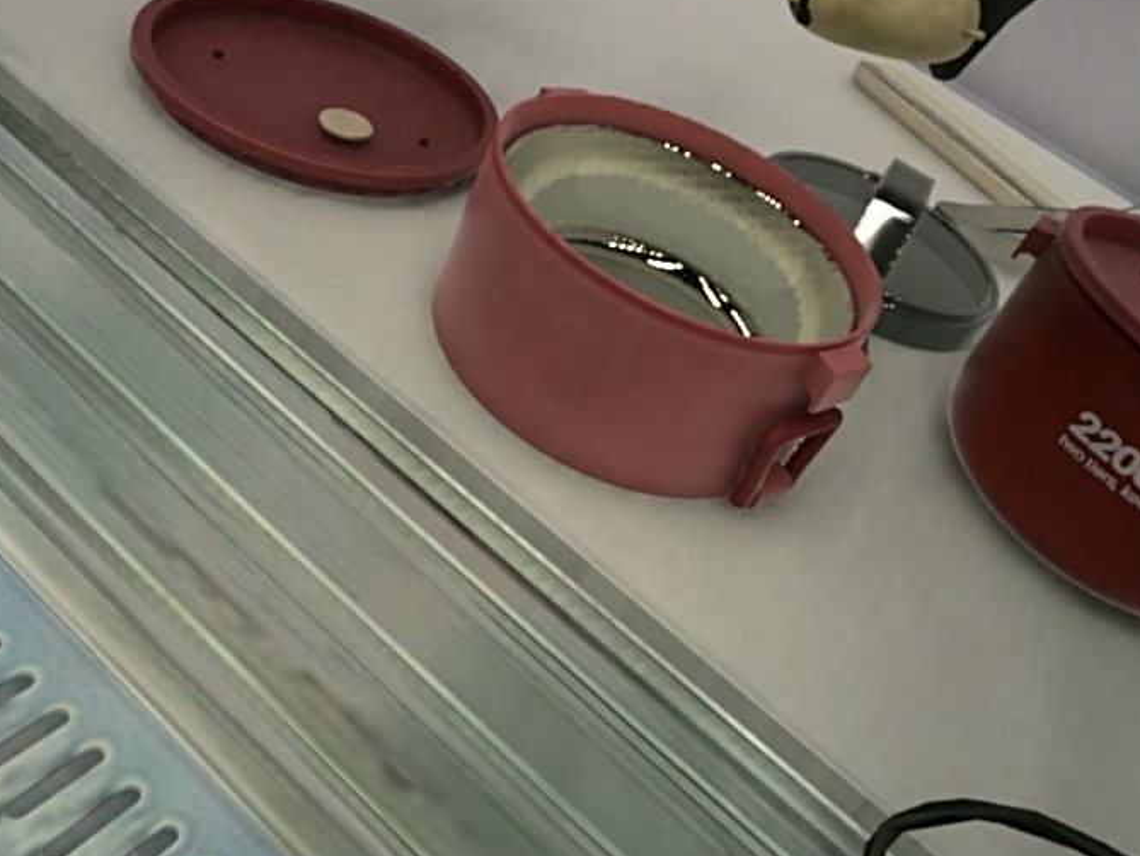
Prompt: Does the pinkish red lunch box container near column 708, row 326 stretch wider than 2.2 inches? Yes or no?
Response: Yes.

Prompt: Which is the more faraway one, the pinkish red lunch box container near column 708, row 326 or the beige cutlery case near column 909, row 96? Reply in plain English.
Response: The more distant is the beige cutlery case.

